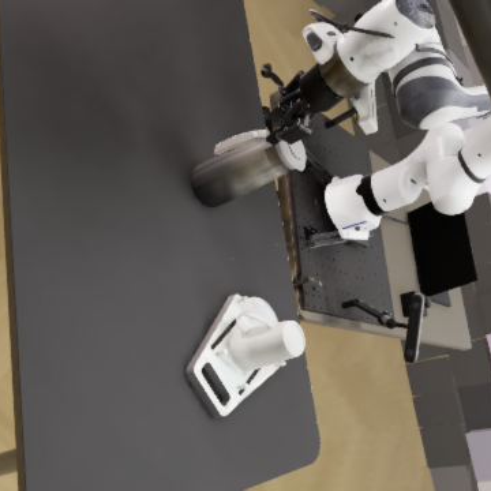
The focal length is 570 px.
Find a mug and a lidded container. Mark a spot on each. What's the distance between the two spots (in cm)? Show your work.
Mug: pixel (278, 340), depth ≈ 105.9 cm
Lidded container: pixel (221, 176), depth ≈ 114.3 cm
Gap across the image ≈ 33.5 cm
Depth gap = 114.3 - 105.9 = 8.4 cm
Total distance = √(gap across the image² + depth gap²) = √(33.5² + 8.4²) = 34.5 cm
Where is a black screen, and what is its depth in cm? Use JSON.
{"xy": [437, 244], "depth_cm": 206.0}
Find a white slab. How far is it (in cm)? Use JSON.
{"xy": [209, 353], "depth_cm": 106.5}
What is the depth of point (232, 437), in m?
1.083
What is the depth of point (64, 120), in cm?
96.9
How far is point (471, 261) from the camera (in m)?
1.941
